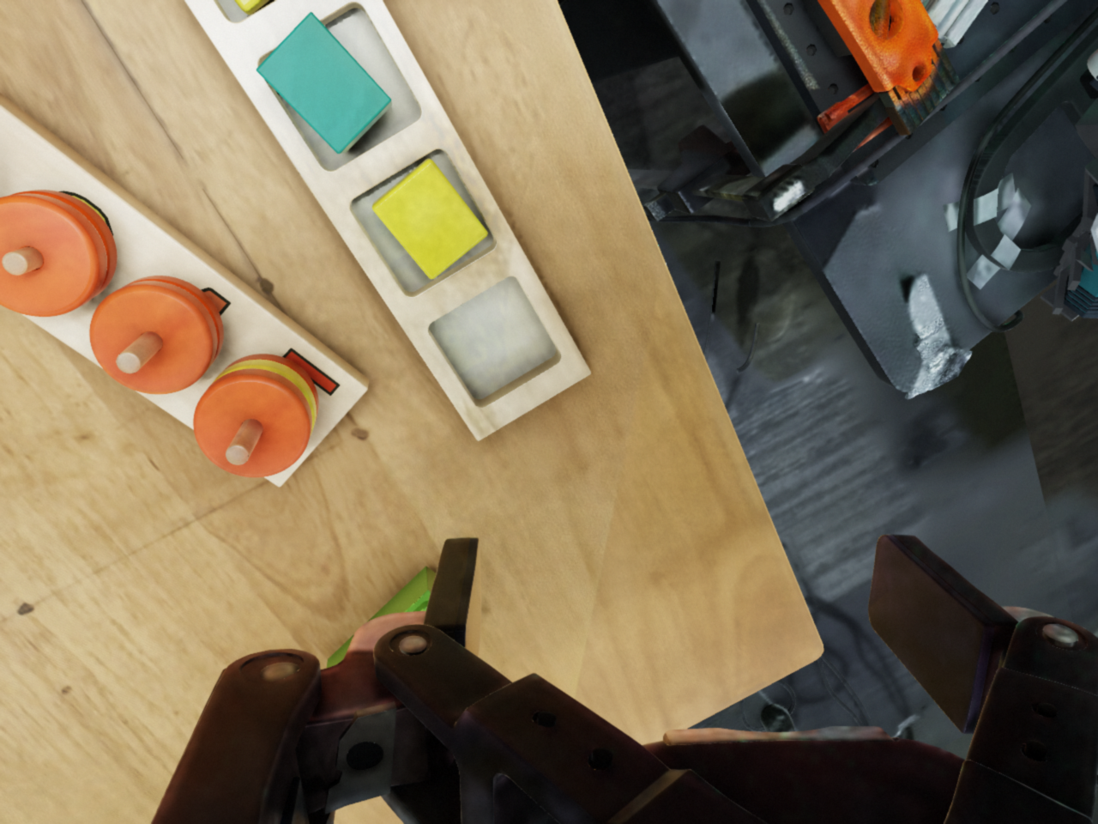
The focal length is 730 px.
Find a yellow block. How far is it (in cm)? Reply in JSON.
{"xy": [440, 219], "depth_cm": 25.5}
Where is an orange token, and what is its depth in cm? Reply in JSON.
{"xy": [248, 385], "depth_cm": 23.9}
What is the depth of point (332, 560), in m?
0.31
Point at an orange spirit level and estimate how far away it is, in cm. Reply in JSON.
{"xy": [895, 68], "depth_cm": 38.3}
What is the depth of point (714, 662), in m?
0.37
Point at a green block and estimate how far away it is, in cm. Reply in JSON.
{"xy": [320, 58], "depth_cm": 21.7}
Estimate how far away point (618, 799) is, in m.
0.08
